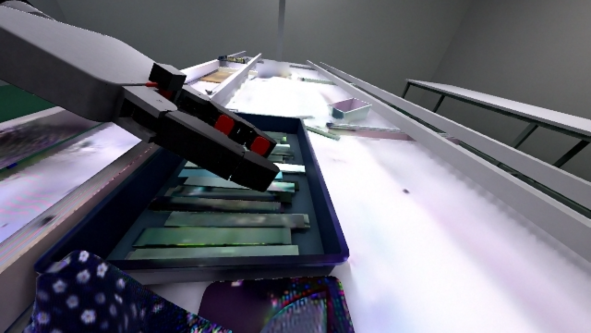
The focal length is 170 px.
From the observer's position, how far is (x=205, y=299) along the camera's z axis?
17.2cm

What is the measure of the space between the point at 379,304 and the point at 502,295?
17.4 cm

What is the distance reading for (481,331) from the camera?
18.9 cm

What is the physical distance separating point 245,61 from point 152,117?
133.6 cm

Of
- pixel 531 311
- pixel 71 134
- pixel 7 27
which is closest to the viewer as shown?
pixel 7 27

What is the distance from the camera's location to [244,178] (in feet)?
0.729

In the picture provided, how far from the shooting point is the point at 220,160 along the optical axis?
0.221m

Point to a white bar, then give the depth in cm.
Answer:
(299, 170), 36.7 cm

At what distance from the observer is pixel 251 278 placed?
0.200 m

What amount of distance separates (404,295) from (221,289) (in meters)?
0.214

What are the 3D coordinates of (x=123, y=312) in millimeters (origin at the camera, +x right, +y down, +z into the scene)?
(-131, 110, 131)

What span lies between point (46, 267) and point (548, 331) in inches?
19.98

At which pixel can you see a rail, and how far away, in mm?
(92, 191), 196 mm

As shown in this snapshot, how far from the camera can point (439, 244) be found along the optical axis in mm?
275

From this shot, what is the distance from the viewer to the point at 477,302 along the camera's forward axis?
0.697ft

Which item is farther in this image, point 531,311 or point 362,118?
point 362,118

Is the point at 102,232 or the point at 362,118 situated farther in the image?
the point at 362,118

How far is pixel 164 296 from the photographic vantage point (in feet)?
0.588

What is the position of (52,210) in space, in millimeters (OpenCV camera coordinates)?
(-242, 44, 172)
